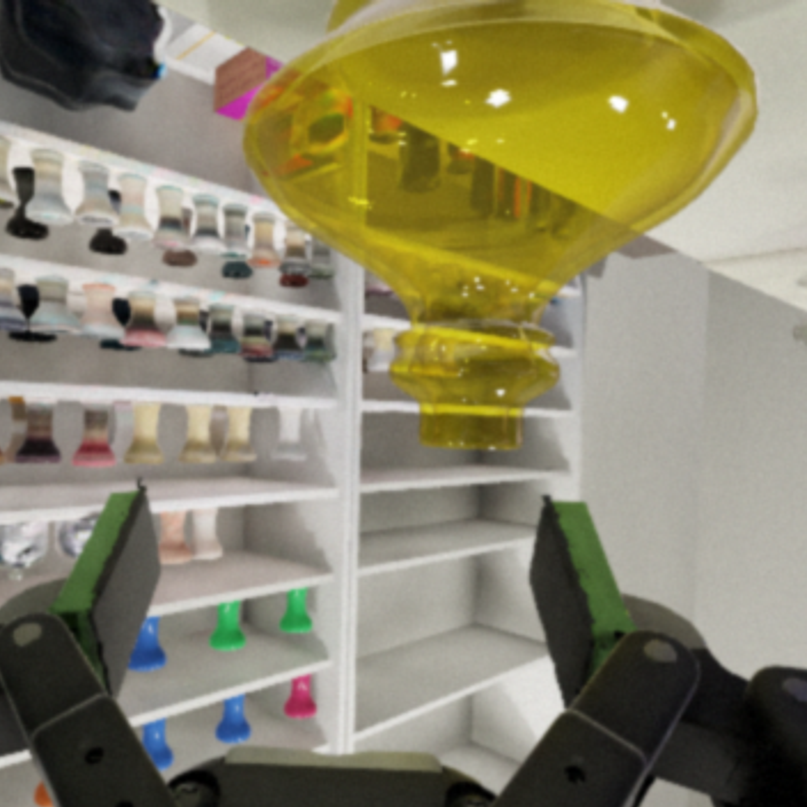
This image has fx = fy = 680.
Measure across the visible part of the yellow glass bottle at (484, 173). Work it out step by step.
Real span ≈ 9.9 cm
Endpoints: (311, 45), (600, 260)
Span in pixels = sqrt((600 - 311)^2 + (260 - 45)^2) = 360 px
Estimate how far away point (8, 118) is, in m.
1.081
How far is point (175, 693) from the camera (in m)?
1.047
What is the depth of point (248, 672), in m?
1.139
